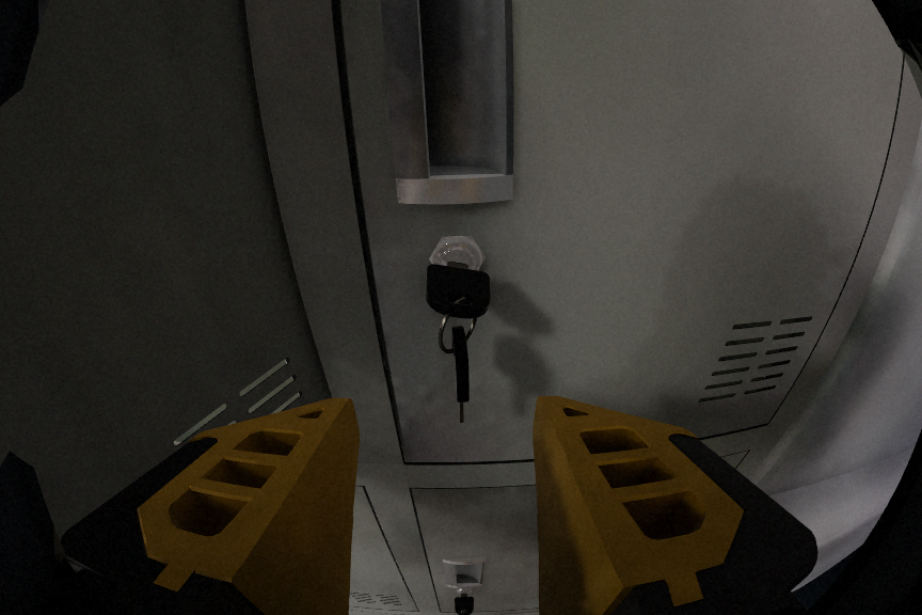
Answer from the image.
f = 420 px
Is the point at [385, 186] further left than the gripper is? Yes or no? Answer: Yes.
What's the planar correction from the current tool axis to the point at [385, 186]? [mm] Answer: left: 23, up: 34
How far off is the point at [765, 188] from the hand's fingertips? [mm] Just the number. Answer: 159
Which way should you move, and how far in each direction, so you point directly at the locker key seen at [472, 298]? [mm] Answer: right: 8, up: 3
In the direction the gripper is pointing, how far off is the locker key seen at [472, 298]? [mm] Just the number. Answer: 49
